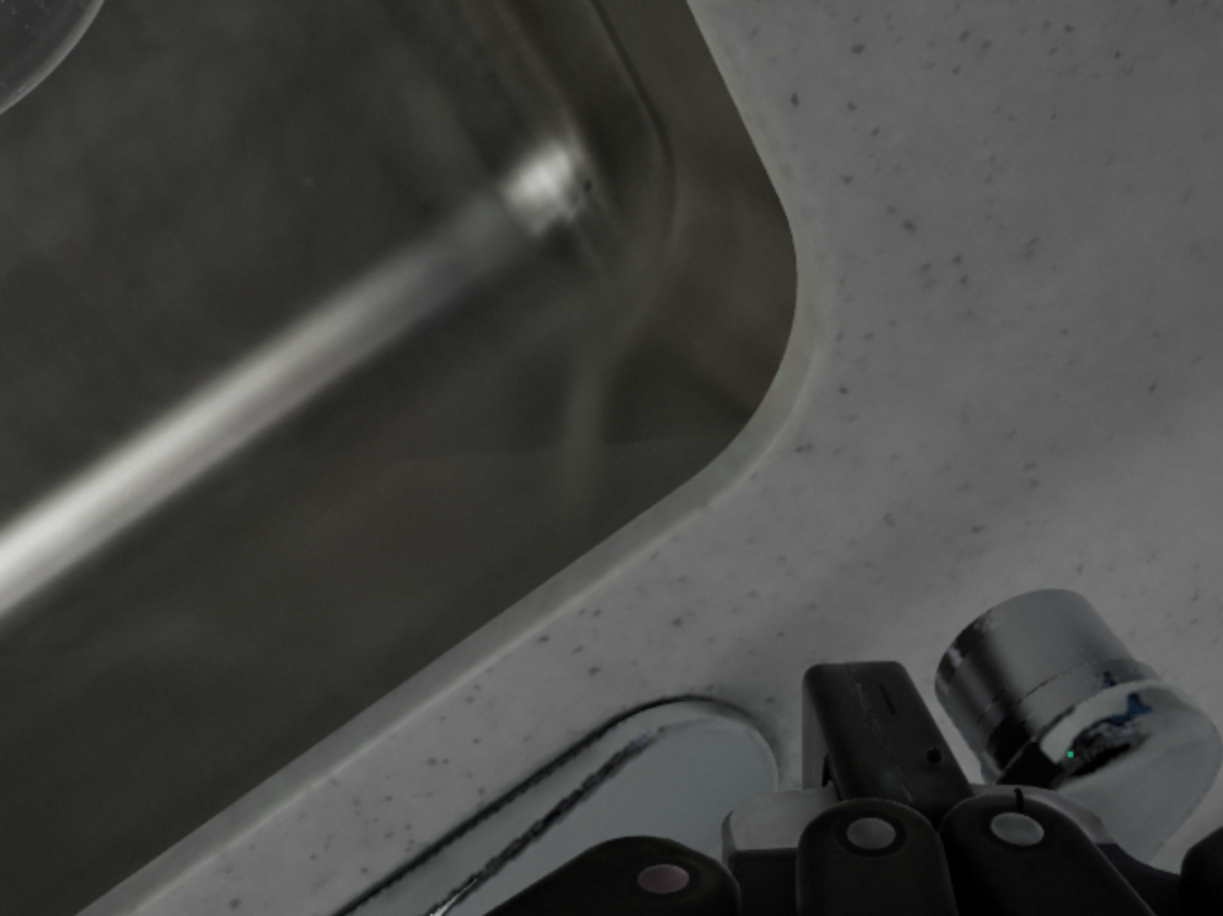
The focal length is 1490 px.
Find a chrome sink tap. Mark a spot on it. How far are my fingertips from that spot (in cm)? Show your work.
Where the fingertips would meet: at (848, 732), depth ≈ 17.1 cm
Chrome sink tap: at (1066, 721), depth ≈ 15.8 cm
Forward = object depth − fingertip depth = 15.8 − 17.1 = -1.3 cm
Right of the fingertips ≈ 2.1 cm
Down from the fingertips ≈ -0.3 cm
Distance = √(forward² + right² + down²) = √((-1.3)² + 2.1² + (-0.3)²) = 2.5 cm
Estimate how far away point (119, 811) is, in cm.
34.8
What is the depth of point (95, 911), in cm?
31.4
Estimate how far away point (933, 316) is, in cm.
30.8
